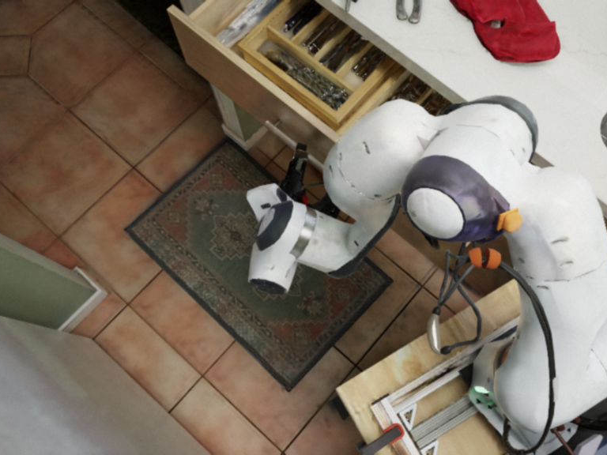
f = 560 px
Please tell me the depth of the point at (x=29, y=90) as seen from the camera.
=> About 2.15 m
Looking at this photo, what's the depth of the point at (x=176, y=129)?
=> About 2.09 m
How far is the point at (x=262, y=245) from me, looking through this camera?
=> About 0.97 m
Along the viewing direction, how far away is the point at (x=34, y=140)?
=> About 2.09 m
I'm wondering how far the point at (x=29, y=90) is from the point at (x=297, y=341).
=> About 1.38 m
